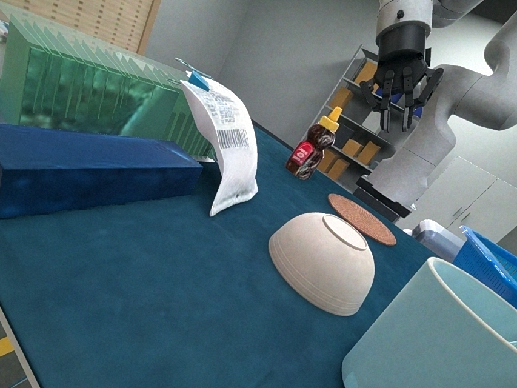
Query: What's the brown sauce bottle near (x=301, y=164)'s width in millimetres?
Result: 60 millimeters
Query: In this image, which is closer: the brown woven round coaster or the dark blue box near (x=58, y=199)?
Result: the dark blue box
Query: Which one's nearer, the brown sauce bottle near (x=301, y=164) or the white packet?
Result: the white packet
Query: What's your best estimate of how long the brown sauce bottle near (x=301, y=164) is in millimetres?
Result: 113 millimeters
